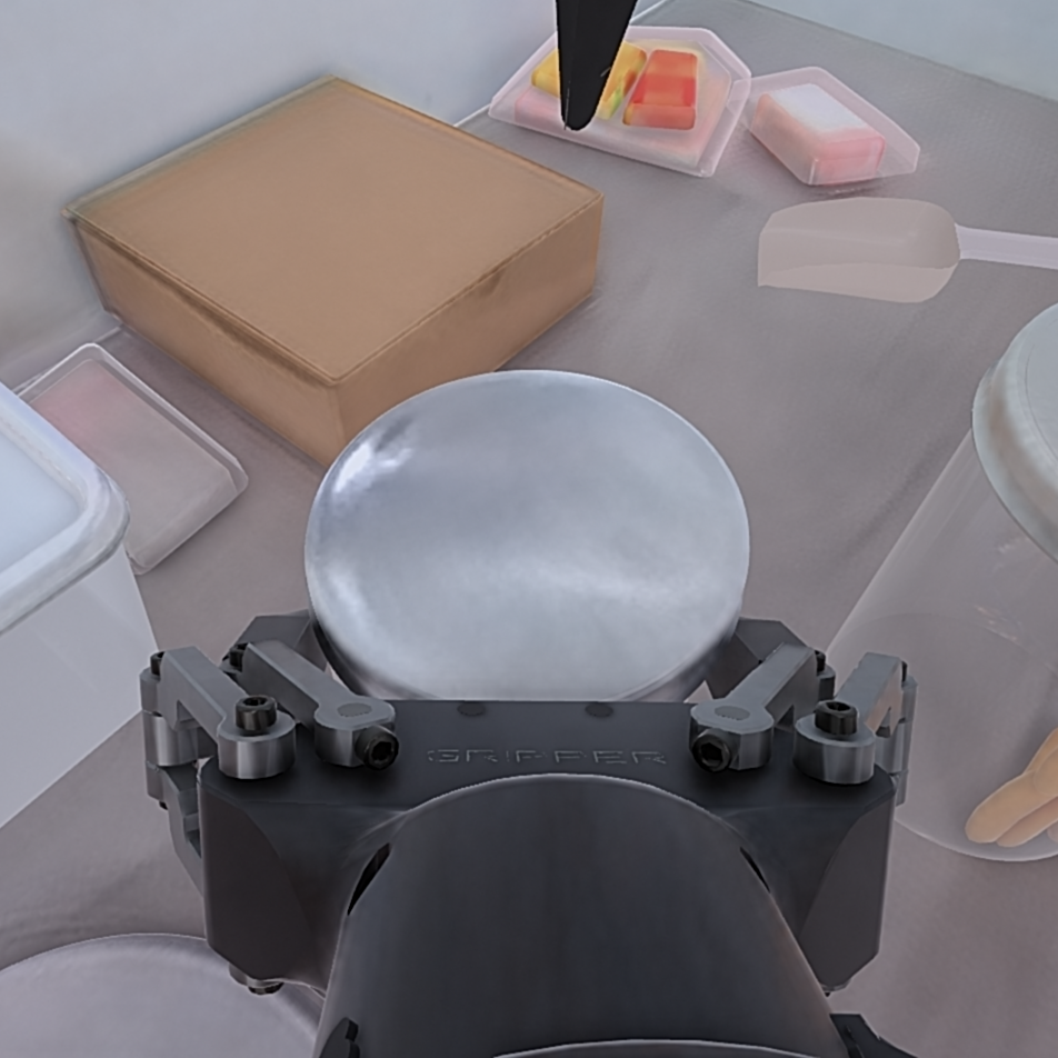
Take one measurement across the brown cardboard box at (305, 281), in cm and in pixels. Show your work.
Physical size ≈ 17.9 cm
Endpoints: (164, 353), (541, 164)
Size in the image = √((541 - 164)² + (353 - 164)²) = 422 px
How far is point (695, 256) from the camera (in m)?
0.442
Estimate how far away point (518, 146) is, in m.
0.503
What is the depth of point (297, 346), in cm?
31.7
